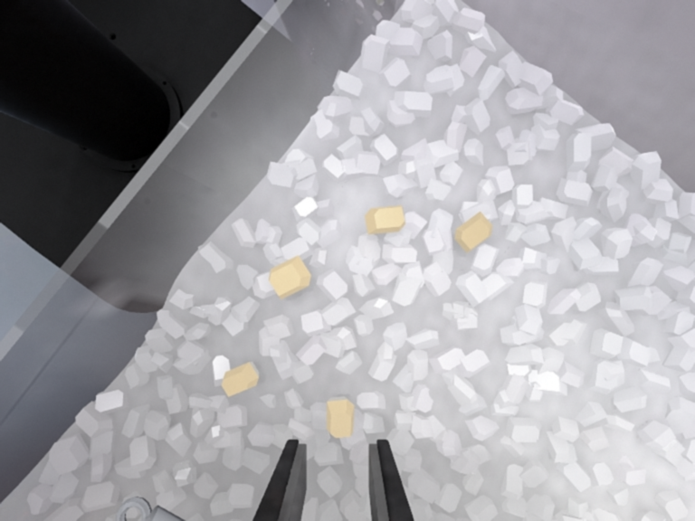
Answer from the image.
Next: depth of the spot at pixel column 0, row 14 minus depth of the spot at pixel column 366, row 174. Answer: around 133 mm
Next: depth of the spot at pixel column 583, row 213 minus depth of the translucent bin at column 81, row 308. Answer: around 55 mm
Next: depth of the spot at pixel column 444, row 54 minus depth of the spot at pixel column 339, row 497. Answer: around -22 mm
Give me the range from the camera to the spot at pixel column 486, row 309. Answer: around 148 mm
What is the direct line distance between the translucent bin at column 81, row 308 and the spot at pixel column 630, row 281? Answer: around 214 mm
